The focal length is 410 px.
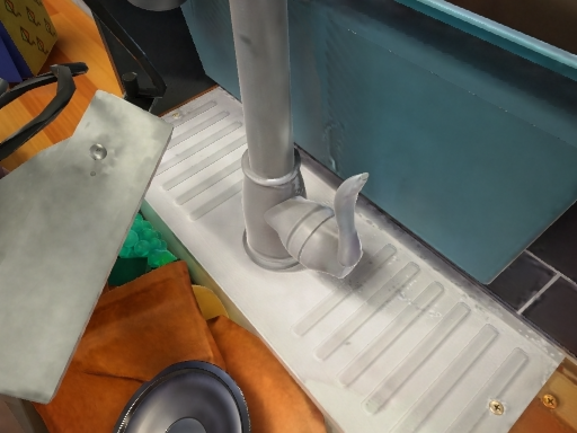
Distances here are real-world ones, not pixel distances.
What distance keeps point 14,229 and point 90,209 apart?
30 millimetres

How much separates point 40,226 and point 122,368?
0.128 m

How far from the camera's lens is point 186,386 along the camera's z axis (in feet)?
0.843

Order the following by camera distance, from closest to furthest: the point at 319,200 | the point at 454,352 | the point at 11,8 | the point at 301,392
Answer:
the point at 454,352 < the point at 301,392 < the point at 319,200 < the point at 11,8

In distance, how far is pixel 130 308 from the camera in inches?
10.41

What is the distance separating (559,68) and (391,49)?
57 mm

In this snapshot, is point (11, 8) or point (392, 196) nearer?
point (392, 196)

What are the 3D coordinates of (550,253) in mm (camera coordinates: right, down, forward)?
(122, 17, 191)

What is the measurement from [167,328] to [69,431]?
0.101 metres

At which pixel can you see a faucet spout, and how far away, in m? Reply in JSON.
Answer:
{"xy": [262, 31], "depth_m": 0.142}

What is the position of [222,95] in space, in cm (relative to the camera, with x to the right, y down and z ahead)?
(-5.8, -10.7, 36.2)

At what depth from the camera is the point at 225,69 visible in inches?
10.37

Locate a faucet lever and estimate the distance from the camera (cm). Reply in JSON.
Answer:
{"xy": [311, 235], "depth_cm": 20.1}

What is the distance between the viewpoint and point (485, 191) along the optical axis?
0.152 metres

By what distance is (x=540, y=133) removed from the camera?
4.69 inches

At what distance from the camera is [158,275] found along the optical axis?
0.275 metres

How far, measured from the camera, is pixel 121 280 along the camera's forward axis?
0.336 metres

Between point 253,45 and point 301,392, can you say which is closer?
point 253,45

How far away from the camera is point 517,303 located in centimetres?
22.7
